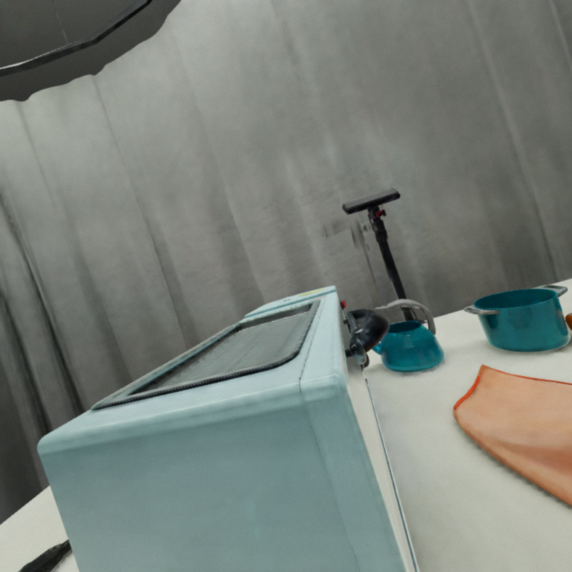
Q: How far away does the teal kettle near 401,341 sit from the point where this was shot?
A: 46.2 cm
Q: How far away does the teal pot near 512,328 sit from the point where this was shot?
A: 39.5 cm
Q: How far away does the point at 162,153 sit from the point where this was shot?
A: 106.2 cm
